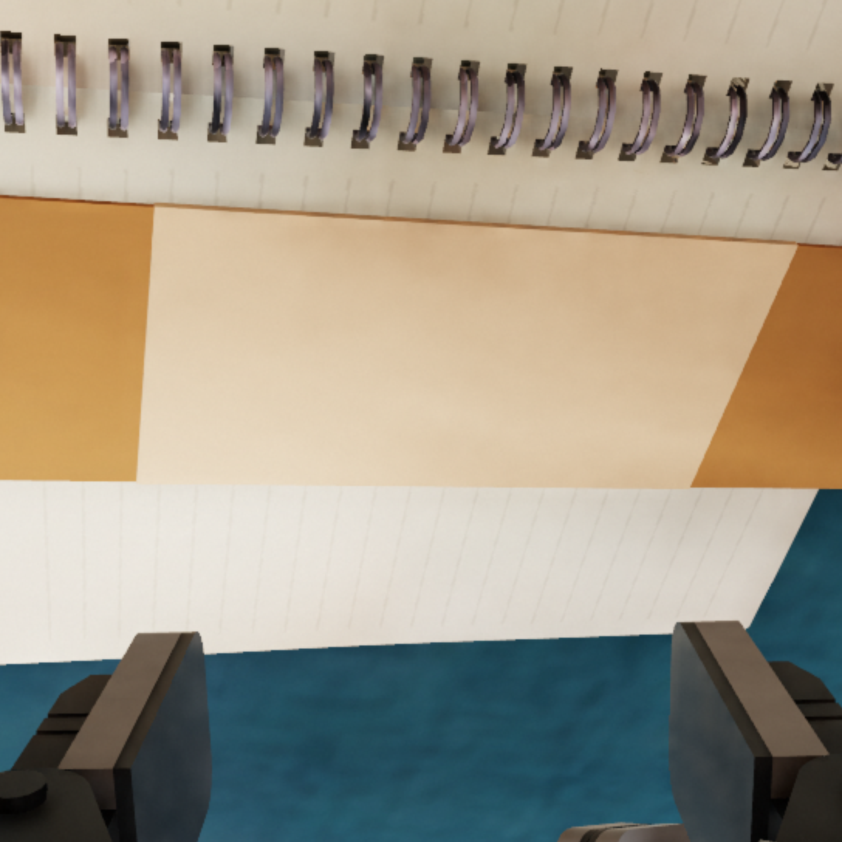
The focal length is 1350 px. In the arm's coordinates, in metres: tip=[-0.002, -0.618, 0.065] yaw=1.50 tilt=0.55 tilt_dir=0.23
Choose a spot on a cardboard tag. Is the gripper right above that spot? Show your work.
Cardboard tag: at (488, 335)
Where the gripper would land: (301, 152)
Gap right in the image ≈ 0.034 m
Gap up in the image ≈ -0.046 m
Image right, in the arm's axes = (cos(yaw), sin(yaw)) = (cos(1.50), sin(1.50)) = (0.071, 0.997)
Image up, in the arm's axes = (-sin(yaw), cos(yaw)) = (-0.997, 0.071)
Move = gap right * image right + gap up * image up = 0.034 * (0.071, 0.997) + (-0.046) * (-0.997, 0.071) = (0.048, 0.031) m
Goal = tip + move = (-0.002, -0.618) + (0.048, 0.031) = (0.046, -0.587) m
Length of the move = sqrt(0.048^2 + 0.031^2) = 0.057 m
Lined up (within 0.02 m)? 0.057 >= 0.02, so no
